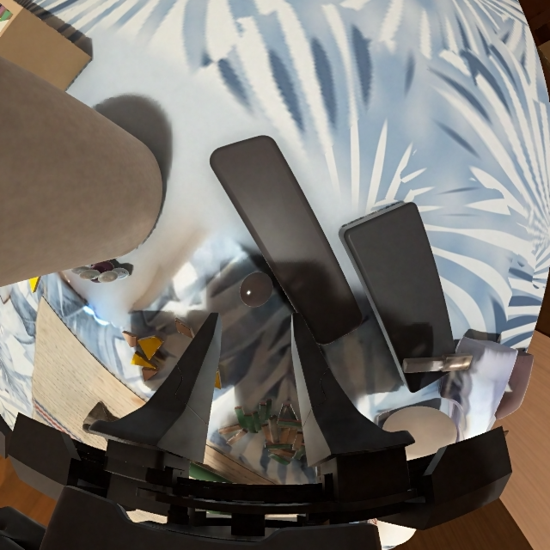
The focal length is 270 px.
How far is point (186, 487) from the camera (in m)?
0.071
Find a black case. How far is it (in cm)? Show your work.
Location: (312, 265)
Endpoints: (261, 253), (317, 220)
Size in pixels = √((317 − 261)² + (253 − 220)²) = 65 px
Real size ≈ 3.5 cm
Depth = focal length × real size / size in pixels = 270 × 3.5 / 65 = 14.5 cm
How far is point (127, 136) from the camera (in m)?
0.112
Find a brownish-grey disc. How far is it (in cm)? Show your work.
Location: (252, 290)
Endpoints: (256, 271), (256, 306)
Size in pixels = 306 − 271 = 35 px
Real size ≈ 2.1 cm
Depth = focal length × real size / size in pixels = 270 × 2.1 / 35 = 16.2 cm
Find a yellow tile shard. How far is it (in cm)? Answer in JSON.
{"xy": [155, 341], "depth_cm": 16.8}
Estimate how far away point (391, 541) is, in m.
0.161
